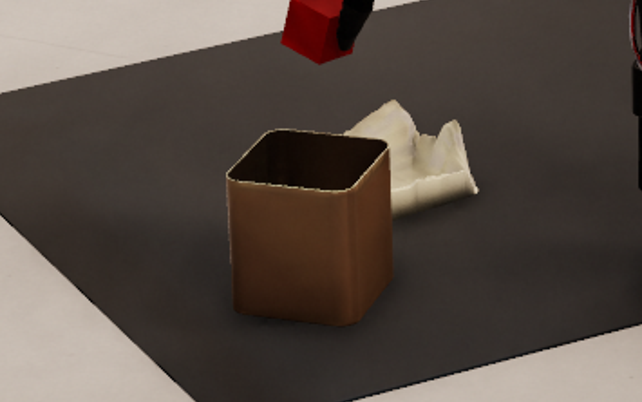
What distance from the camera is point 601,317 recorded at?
1929 millimetres

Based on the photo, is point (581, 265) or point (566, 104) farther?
point (566, 104)

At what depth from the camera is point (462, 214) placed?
2.058m

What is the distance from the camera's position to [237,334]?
1.927 m

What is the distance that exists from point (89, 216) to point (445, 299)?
24.1cm

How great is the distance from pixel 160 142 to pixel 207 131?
0.032m

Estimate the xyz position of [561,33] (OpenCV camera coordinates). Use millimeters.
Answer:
(157, -109, 2308)

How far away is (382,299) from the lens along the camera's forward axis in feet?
6.428

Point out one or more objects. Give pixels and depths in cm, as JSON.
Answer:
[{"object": "brown box", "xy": [331, 274], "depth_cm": 191.7}, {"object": "red cube", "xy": [308, 26], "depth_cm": 198.1}]

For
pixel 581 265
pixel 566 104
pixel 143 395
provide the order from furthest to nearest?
pixel 566 104 > pixel 581 265 > pixel 143 395

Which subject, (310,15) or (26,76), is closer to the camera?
(310,15)

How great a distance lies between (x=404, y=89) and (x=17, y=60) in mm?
262

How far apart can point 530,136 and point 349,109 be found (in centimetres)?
12.2

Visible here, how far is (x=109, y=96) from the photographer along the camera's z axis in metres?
2.239

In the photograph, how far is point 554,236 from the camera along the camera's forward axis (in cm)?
202.6

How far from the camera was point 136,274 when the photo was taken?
200.1cm

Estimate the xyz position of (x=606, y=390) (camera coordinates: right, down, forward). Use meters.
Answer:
(0.150, 0.099, 1.856)

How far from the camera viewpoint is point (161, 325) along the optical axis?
194.1cm
